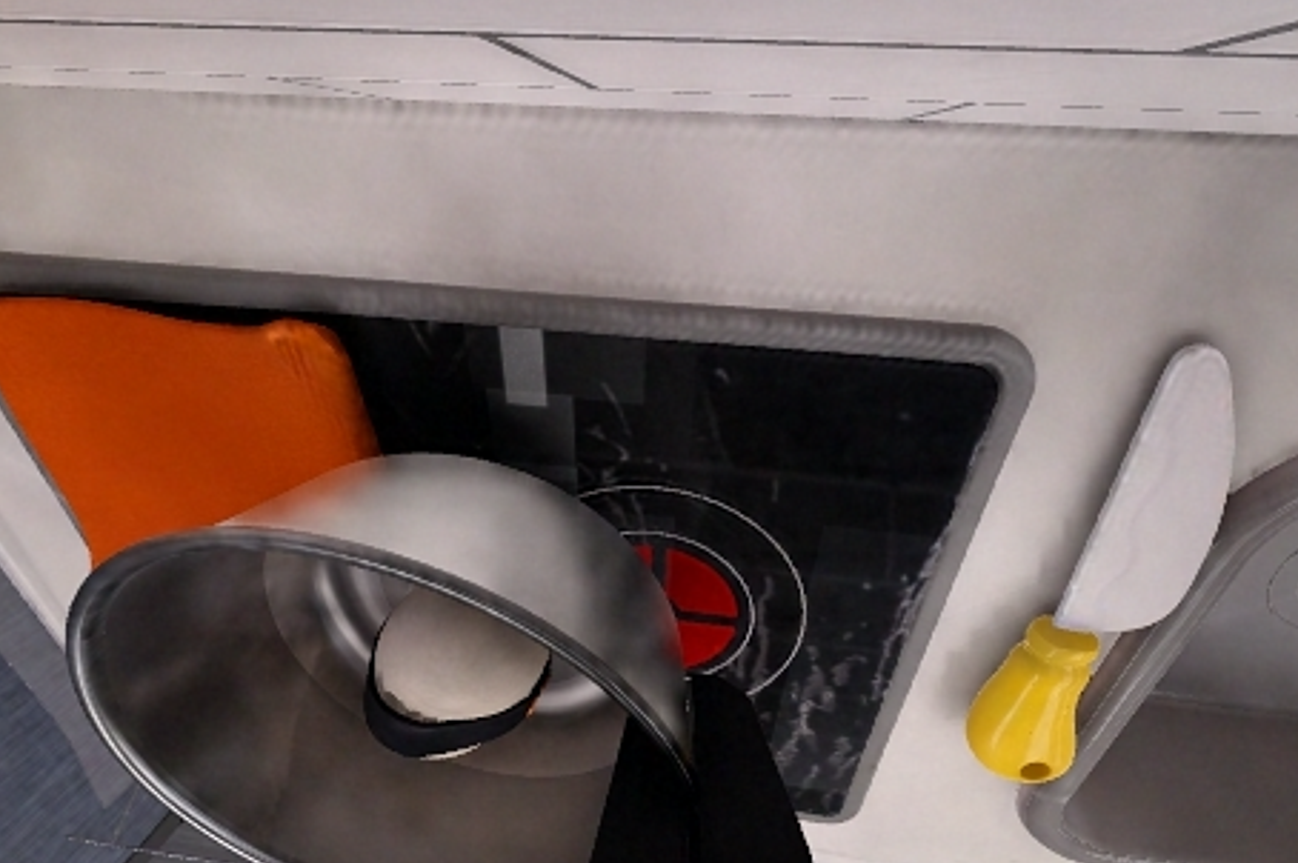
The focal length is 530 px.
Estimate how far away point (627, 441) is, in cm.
13.6
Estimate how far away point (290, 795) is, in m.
0.132
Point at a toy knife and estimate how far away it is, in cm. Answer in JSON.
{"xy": [1142, 555], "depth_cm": 13.1}
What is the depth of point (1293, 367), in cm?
11.2
